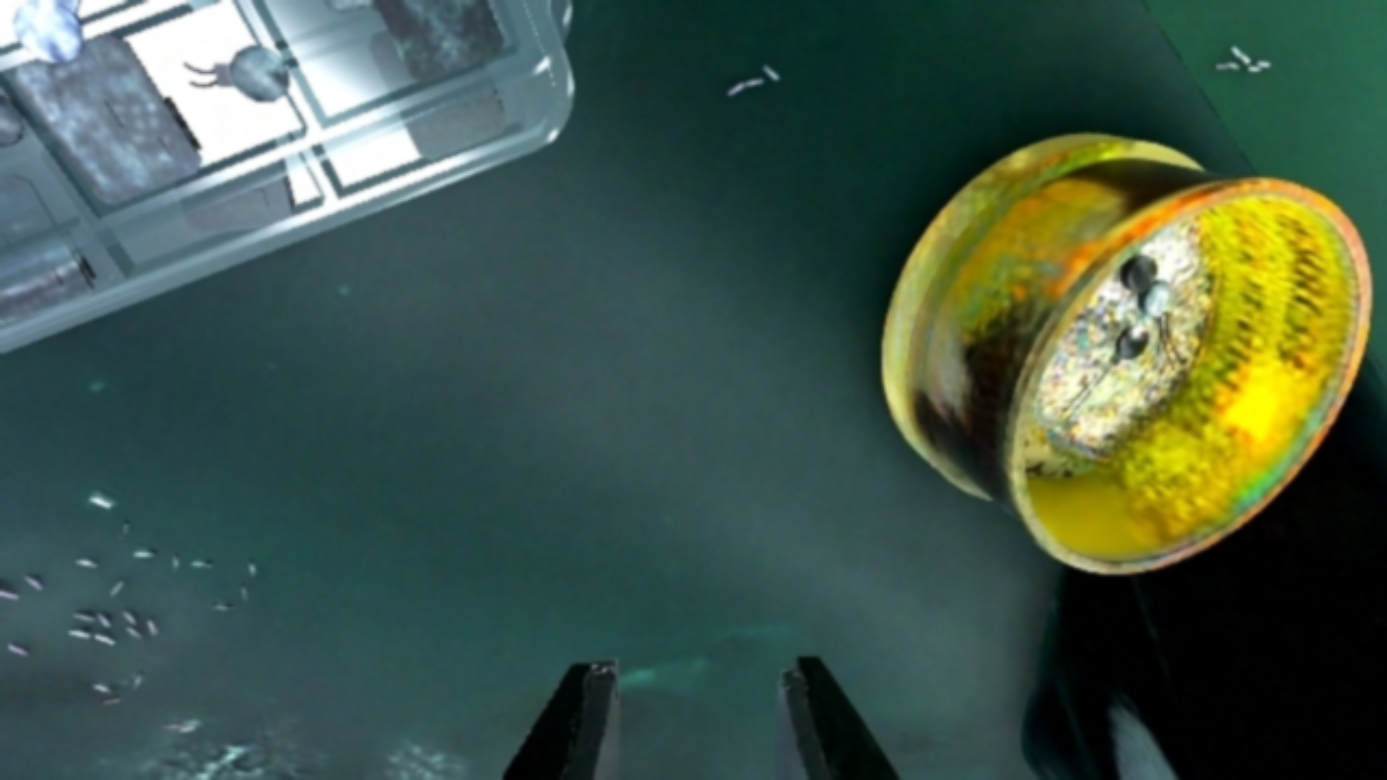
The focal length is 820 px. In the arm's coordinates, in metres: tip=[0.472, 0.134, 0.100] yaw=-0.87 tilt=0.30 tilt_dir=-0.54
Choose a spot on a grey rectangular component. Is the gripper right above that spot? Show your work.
Grey rectangular component: at (105, 102)
Spot straight below the gripper: (579, 402)
Gap right in the image ~ -0.066 m
Gap up in the image ~ 0.060 m
Image right, in the arm's axes = (cos(yaw), sin(yaw)) = (cos(-0.87), sin(-0.87)) = (0.645, -0.764)
Image up, in the arm's axes = (-sin(yaw), cos(yaw)) = (0.764, 0.645)
Move = gap right * image right + gap up * image up = -0.066 * (0.645, -0.764) + 0.060 * (0.764, 0.645) = (0.003, 0.089) m
Target = tip + move = (0.472, 0.134) + (0.003, 0.089) = (0.475, 0.223) m
Length of the move = sqrt(0.003**2 + 0.089**2) = 0.089 m
Lined up (within 0.02 m)? 0.089 >= 0.02, so no
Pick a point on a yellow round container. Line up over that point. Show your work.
Yellow round container: at (967, 280)
Spot straight below the gripper: (579, 402)
Gap right in the image ~ 0.075 m
Gap up in the image ~ 0.025 m
Image right, in the arm's axes = (cos(yaw), sin(yaw)) = (cos(-0.87), sin(-0.87)) = (0.645, -0.764)
Image up, in the arm's axes = (-sin(yaw), cos(yaw)) = (0.764, 0.645)
Move = gap right * image right + gap up * image up = 0.075 * (0.645, -0.764) + 0.025 * (0.764, 0.645) = (0.067, -0.041) m
Target = tip + move = (0.472, 0.134) + (0.067, -0.041) = (0.539, 0.093) m
Length of the move = sqrt(0.067**2 + (-0.041)**2) = 0.079 m
Lined up before the move (within 0.02 m)? 0.079 >= 0.02, so no
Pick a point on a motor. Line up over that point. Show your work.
Motor: at (1125, 345)
Spot straight below the gripper: (579, 402)
Gap right in the image ~ 0.118 m
Gap up in the image ~ 0.006 m
Image right, in the arm's axes = (cos(yaw), sin(yaw)) = (cos(-0.87), sin(-0.87)) = (0.645, -0.764)
Image up, in the arm's axes = (-sin(yaw), cos(yaw)) = (0.764, 0.645)
Move = gap right * image right + gap up * image up = 0.118 * (0.645, -0.764) + 0.006 * (0.764, 0.645) = (0.081, -0.086) m
Target = tip + move = (0.472, 0.134) + (0.081, -0.086) = (0.553, 0.048) m
Length of the move = sqrt(0.081**2 + (-0.086)**2) = 0.118 m
Lined up before the move (within 0.02 m)? 0.118 >= 0.02, so no
